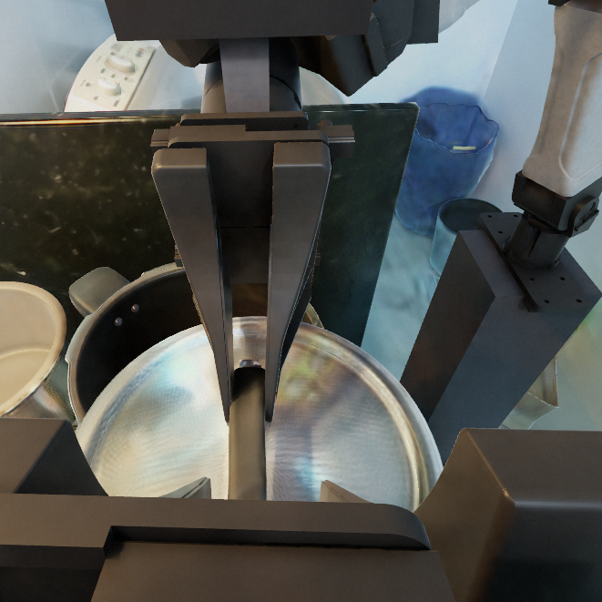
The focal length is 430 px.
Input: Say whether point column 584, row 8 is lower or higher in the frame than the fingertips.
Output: higher
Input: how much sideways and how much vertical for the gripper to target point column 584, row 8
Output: right: 25.2cm, up: 18.5cm
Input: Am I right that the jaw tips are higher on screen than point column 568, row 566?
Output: yes
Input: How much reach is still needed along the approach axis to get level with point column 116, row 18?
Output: 6.5cm
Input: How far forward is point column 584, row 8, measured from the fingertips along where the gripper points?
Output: 31.0cm
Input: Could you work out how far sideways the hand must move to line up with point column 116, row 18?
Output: left: 5.4cm
